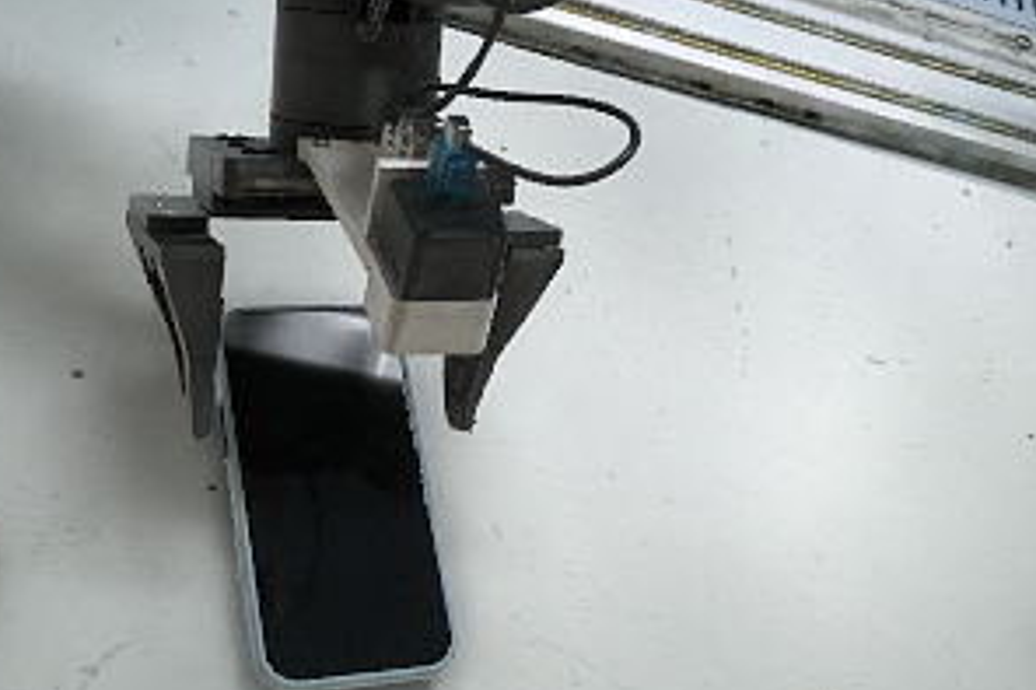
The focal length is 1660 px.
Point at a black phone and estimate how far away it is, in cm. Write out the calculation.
Position in the image: (334, 394)
Edges: (312, 308), (361, 672)
Size in the image = √((361 − 312)² + (672 − 308)²) = 367 px
Actual size ≈ 14.3 cm
Depth = focal length × actual size / size in the image = 1660 × 14.3 / 367 = 64.7 cm
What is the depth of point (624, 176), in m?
0.748
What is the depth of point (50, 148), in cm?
65.0
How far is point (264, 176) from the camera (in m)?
0.530
